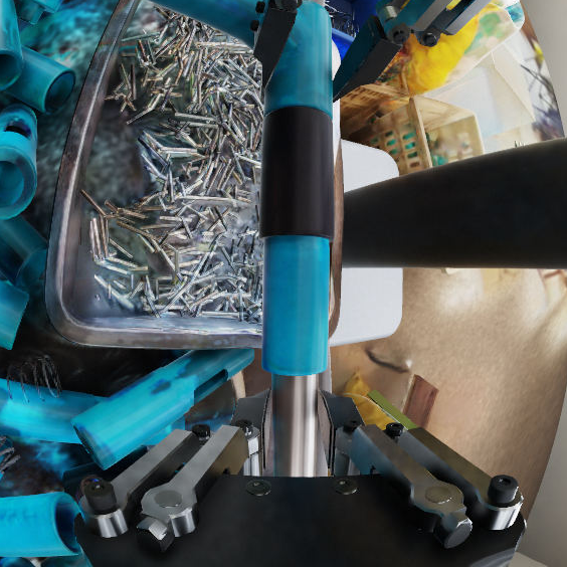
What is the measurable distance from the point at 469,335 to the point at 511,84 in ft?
3.731

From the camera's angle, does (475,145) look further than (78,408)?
Yes

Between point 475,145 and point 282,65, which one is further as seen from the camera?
point 475,145

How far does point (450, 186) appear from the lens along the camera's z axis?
1.005 feet

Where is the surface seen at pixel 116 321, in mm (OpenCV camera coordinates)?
(-89, 20, 161)

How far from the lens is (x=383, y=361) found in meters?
1.127

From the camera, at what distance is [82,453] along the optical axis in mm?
169

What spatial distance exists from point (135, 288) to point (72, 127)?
0.096 metres

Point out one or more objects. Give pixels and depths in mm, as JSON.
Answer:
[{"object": "metal tray", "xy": [142, 339], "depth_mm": 161}, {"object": "black sleeve", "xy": [287, 151], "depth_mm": 133}, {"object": "turquoise sleeve", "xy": [306, 269], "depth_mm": 135}]

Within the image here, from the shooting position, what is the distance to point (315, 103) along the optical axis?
134 mm

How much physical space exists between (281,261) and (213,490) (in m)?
0.092

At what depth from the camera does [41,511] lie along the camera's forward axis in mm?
88

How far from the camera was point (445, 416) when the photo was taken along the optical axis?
4.417 ft

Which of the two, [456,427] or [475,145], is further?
[456,427]

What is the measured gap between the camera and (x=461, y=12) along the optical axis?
80mm

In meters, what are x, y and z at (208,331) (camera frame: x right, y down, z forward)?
(-0.042, 0.026, 0.181)

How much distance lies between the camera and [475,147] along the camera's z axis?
0.921 m

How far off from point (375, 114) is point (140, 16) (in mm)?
1114
